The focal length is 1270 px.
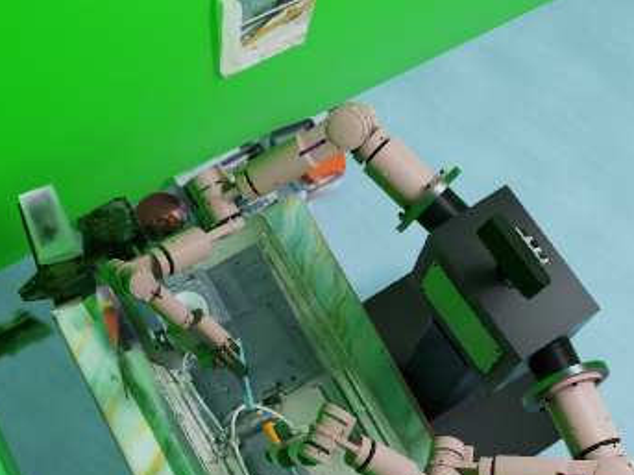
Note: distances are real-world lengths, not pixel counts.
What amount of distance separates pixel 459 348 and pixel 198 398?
0.55 metres

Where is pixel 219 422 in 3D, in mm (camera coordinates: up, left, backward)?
(-386, 204, -2628)

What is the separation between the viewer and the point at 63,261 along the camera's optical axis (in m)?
3.05

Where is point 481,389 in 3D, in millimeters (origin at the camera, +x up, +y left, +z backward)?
(-385, -417, -3234)

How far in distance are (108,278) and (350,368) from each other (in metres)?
0.59

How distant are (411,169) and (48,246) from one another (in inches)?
39.33

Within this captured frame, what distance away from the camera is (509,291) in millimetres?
2343

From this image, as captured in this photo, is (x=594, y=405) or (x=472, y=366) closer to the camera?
(x=594, y=405)

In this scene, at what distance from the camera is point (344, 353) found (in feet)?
8.87

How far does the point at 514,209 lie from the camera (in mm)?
2399

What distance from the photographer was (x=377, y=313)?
3.28 m

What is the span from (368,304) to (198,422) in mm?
774

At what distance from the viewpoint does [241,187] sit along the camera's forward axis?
247.9 centimetres

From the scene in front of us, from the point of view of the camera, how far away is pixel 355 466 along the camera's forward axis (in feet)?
7.28

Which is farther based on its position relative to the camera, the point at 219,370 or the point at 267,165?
the point at 219,370

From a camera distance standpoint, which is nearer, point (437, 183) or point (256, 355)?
point (437, 183)

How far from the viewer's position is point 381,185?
248.1 centimetres
